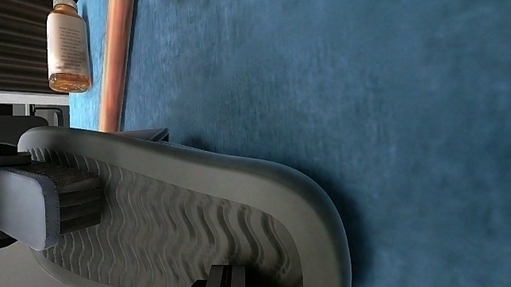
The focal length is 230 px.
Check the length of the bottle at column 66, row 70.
0.169 m.

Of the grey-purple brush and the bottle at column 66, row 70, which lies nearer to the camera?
The grey-purple brush.

